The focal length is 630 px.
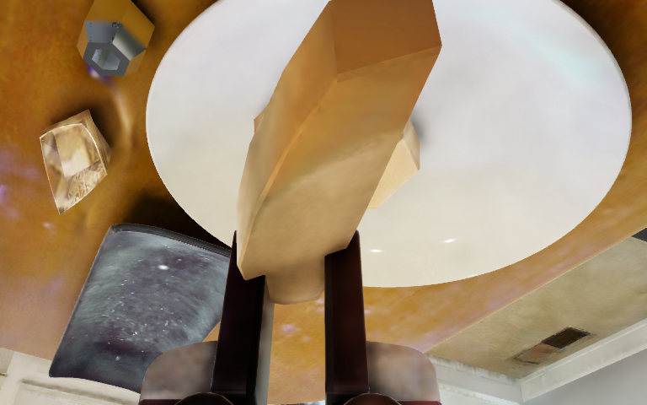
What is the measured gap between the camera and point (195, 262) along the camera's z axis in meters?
0.41

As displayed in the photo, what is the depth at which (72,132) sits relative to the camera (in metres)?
0.33

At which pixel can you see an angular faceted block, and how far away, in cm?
[71,172], 32.3 cm

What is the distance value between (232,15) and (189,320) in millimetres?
284

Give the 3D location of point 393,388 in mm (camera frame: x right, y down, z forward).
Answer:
(11, 31, 104)

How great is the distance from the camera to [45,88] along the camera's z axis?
311mm

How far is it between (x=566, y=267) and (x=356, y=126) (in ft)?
1.15

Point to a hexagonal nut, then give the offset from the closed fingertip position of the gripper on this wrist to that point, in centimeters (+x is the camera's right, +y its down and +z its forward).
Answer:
(109, 41), offset (-8.0, -7.7, 11.8)

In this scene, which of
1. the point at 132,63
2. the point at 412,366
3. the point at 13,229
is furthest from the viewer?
the point at 13,229

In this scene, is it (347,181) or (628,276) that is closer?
(347,181)

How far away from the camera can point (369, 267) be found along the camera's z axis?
0.38 meters

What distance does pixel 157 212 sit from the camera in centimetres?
38.6

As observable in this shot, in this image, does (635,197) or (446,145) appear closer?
(446,145)

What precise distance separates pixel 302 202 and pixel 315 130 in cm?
1.8

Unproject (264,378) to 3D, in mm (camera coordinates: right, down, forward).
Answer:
(-11, 32, 116)

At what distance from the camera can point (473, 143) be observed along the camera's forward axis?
1.029 feet

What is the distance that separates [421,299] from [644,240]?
1.51 meters

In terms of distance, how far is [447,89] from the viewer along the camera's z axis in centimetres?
28.8

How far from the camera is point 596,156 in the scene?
29.0 centimetres

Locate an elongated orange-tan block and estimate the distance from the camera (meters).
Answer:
(316, 141), 0.091 meters
